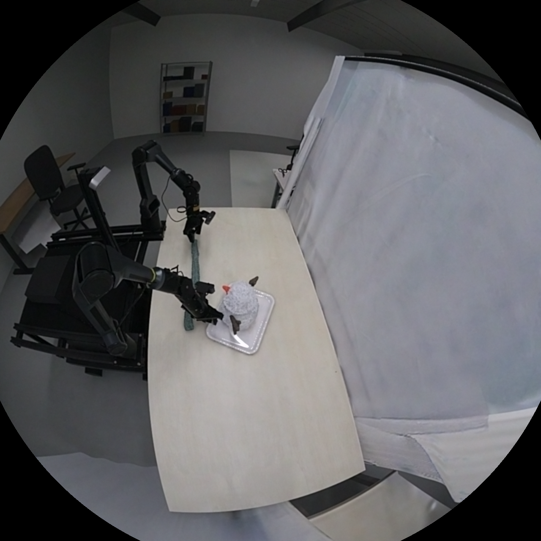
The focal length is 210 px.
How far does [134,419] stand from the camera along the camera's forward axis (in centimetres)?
90.9

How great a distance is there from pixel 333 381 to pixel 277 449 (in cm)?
32.7

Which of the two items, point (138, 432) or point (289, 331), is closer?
point (289, 331)

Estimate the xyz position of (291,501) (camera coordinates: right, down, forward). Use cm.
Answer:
(10.4, 114.9, 56.0)

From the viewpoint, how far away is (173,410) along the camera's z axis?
0.514m

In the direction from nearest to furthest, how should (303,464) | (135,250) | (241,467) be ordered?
(241,467), (303,464), (135,250)

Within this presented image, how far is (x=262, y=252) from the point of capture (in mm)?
998

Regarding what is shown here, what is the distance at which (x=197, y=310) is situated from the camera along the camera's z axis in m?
0.598

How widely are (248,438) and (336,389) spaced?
366 millimetres

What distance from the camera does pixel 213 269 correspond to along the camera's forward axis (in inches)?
34.71

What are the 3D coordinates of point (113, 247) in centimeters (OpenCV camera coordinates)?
(-52.7, -7.8, 55.5)

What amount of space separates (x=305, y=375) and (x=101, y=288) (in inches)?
26.88

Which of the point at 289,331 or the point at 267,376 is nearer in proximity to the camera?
the point at 267,376

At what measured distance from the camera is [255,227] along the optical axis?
1.100 meters

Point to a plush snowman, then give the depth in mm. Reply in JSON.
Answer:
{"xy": [244, 301], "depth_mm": 617}

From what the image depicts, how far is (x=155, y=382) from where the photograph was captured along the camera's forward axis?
0.555 m

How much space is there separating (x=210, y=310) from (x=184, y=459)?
52.5 cm

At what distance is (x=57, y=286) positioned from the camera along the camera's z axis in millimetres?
557
